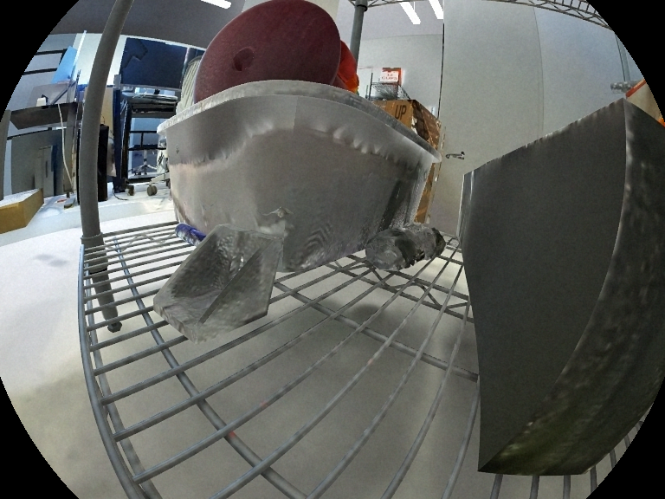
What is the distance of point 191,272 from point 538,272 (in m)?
0.174

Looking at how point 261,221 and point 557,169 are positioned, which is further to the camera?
point 261,221

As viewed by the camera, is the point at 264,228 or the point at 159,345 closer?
the point at 159,345

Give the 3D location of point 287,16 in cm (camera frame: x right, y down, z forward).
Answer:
(-3.5, -18.1, 12.7)

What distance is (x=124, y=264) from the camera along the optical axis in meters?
0.170

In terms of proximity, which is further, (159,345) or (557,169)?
(159,345)

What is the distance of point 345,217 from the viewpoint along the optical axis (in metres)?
0.207

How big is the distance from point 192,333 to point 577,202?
16.1cm

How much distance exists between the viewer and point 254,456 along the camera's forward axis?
0.202 feet

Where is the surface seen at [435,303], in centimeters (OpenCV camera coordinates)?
(10.5, 5.5, 23.0)

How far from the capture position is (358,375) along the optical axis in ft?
0.349

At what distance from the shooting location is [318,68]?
13.9 cm

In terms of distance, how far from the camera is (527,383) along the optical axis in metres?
0.051

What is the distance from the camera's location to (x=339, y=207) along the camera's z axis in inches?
7.67

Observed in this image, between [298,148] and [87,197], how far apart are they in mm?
250

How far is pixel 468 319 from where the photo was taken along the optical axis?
21.3 centimetres

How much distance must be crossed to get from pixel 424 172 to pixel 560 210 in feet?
1.002
